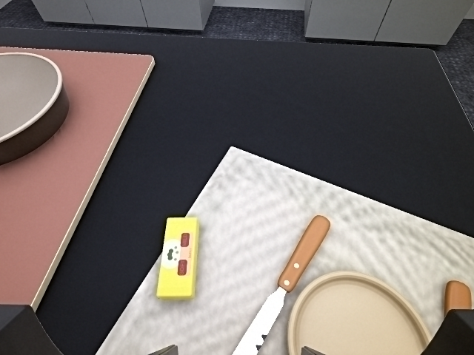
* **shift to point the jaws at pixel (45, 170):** 25.0 cm left, 3.5 cm up
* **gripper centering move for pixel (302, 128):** 9.0 cm right, 8.1 cm up
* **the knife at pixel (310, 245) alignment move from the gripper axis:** 7.4 cm right, 2.3 cm down
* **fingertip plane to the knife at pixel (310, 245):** 14.2 cm
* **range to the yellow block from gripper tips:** 13.6 cm
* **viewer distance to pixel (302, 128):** 39.1 cm
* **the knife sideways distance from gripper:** 7.4 cm right
